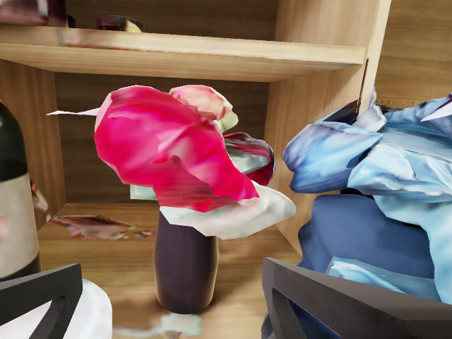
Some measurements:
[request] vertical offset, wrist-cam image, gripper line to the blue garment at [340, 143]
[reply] 0.052 meters up
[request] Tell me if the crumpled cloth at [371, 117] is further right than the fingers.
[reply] yes
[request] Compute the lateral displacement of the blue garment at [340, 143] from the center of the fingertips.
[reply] 0.134 meters to the right
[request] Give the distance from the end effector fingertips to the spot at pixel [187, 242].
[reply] 0.109 meters
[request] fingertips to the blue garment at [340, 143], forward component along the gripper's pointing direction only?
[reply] 0.111 meters
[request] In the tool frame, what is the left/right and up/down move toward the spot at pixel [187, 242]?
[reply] 0.003 meters to the right and 0.035 meters down
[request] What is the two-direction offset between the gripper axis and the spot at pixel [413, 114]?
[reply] 0.199 meters to the right and 0.077 meters up
